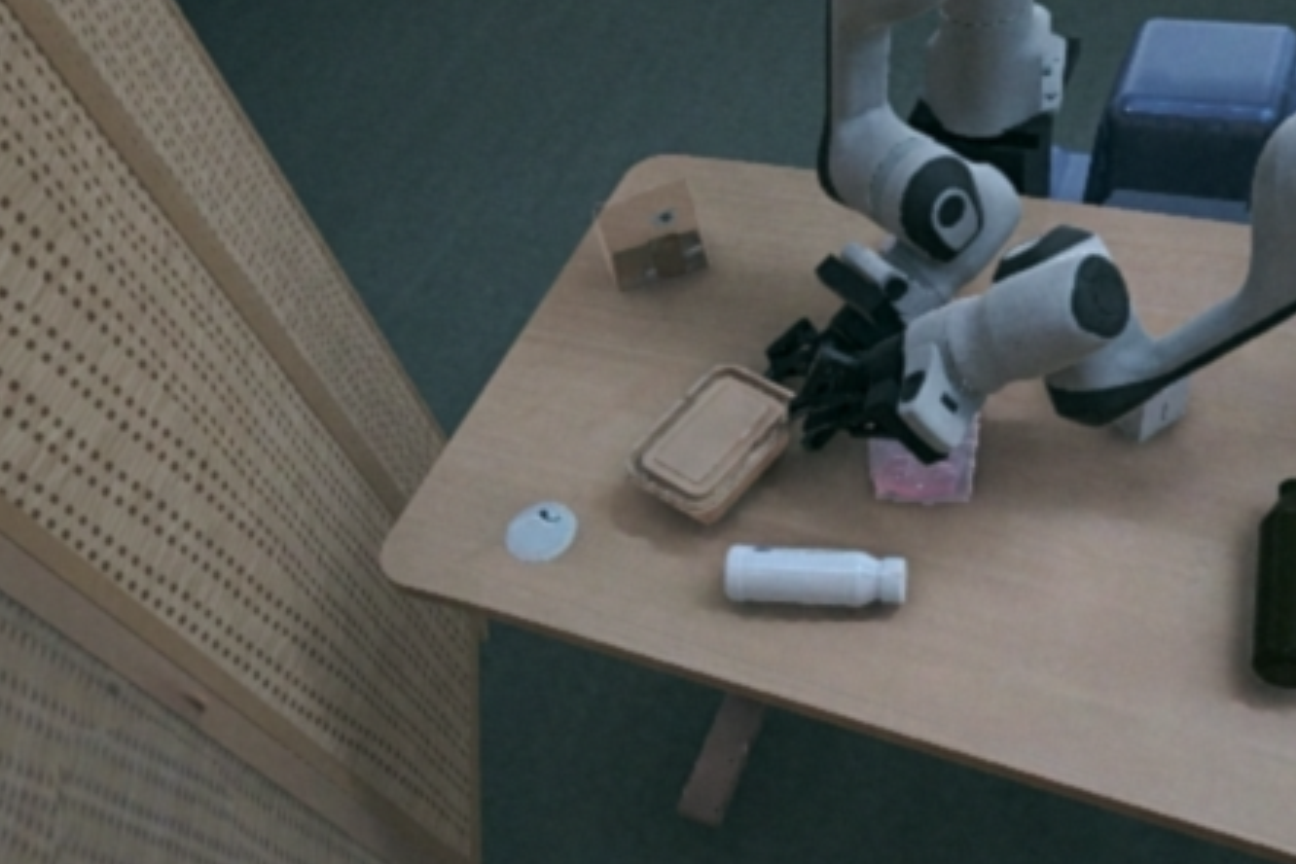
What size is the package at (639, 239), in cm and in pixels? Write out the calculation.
Actual size ≈ 11.9 cm
Endpoints: (603, 250), (700, 222)
Apparent size = √((700 − 603)² + (250 − 222)²) = 101 px
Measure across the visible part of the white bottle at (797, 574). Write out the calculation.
Actual size ≈ 14.8 cm
Endpoints: (724, 571), (880, 579)
Apparent size = √((880 − 724)² + (579 − 571)²) = 156 px
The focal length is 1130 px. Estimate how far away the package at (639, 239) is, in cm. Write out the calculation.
Distance from the camera = focal length × actual size / apparent size = 1130 × 11.9 / 101 = 133.1 cm
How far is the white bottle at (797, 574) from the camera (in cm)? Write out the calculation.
Distance from the camera = focal length × actual size / apparent size = 1130 × 14.8 / 156 = 107.2 cm
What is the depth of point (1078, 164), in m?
1.909
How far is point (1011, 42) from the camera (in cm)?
133.2
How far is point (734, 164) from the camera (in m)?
1.494
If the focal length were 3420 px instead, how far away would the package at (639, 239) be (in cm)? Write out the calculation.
Distance from the camera = focal length × actual size / apparent size = 3420 × 11.9 / 101 = 403.0 cm
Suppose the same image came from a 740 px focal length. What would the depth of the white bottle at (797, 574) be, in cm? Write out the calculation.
Distance from the camera = focal length × actual size / apparent size = 740 × 14.8 / 156 = 70.2 cm
